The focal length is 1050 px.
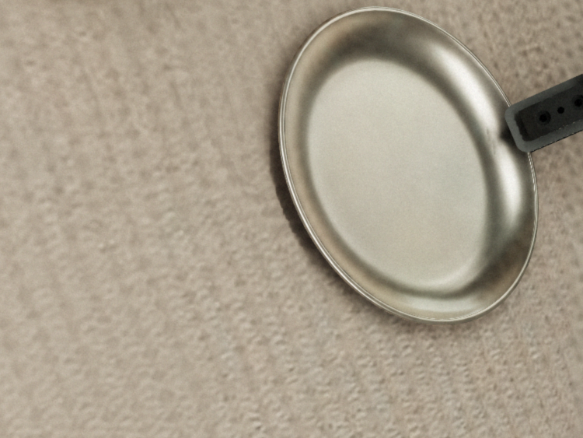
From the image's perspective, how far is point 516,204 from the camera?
473 millimetres

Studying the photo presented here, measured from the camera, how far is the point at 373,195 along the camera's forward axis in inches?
17.15

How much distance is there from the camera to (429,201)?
452mm

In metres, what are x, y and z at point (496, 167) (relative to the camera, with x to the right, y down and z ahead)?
(0.094, -0.023, 0.478)

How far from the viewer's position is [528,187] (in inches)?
18.69

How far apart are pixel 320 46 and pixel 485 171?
0.100m

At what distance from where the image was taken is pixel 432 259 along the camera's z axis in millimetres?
444

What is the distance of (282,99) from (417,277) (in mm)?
94

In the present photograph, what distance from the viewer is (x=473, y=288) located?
17.59 inches

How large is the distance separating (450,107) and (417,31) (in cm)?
3.8

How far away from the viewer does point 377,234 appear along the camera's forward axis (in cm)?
43.1

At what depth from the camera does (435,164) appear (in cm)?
46.1

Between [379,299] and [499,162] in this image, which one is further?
[499,162]

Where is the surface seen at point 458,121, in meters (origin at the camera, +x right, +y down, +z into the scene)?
(0.076, -0.044, 0.476)

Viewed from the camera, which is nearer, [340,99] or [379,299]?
[379,299]

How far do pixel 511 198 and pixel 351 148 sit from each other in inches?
3.41

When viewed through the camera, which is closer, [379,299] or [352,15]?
[379,299]

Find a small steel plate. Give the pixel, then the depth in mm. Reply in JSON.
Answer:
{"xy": [371, 103], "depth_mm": 450}
